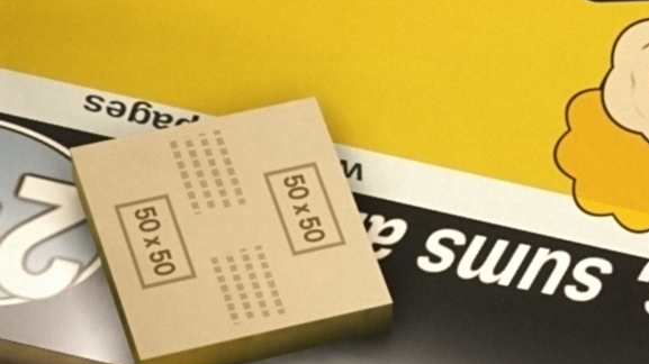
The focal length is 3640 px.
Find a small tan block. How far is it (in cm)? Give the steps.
Pixel: (255, 209)
Edge pixels: (103, 269), (357, 208)
Span in pixels = √((357 − 103)² + (269 − 208)²) = 261 px
Actual span ≈ 5.1 cm
Depth = focal length × actual span ÷ span in pixels = 3640 × 5.1 ÷ 261 = 71.1 cm
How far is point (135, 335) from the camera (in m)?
0.69
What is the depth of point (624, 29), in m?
0.76
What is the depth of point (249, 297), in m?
0.70
